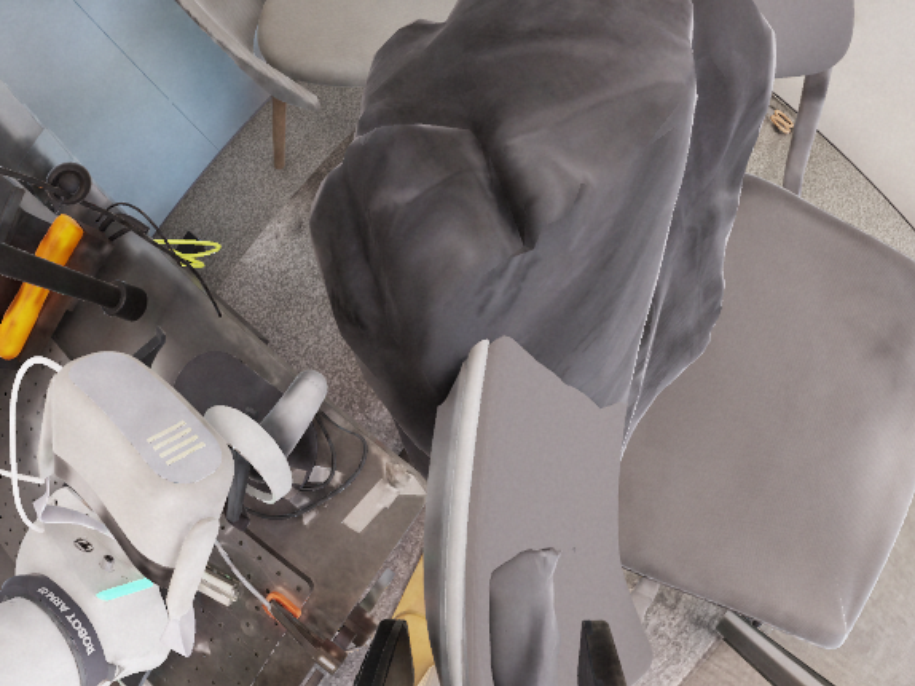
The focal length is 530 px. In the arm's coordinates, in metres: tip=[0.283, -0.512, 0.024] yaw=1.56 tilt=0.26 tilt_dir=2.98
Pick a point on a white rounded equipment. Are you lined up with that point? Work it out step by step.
White rounded equipment: at (157, 466)
Going straight down, the gripper lands at: (494, 628)
Error right in the image ≈ -0.213 m
Error up in the image ≈ 0.024 m
Image right, in the arm's axes = (cos(yaw), sin(yaw)) = (cos(1.56), sin(1.56)) = (0.011, 1.000)
Image up, in the arm's axes = (-sin(yaw), cos(yaw)) = (-1.000, 0.011)
Move = error right × image right + error up × image up = -0.213 × (0.011, 1.000) + 0.024 × (-1.000, 0.011) = (-0.026, -0.213) m
Goal = tip + move = (0.283, -0.512) + (-0.026, -0.213) = (0.257, -0.725) m
Length of the move = √((-0.026)² + (-0.213)²) = 0.215 m
Lined up (within 0.02 m)? 0.215 ≥ 0.02, so no
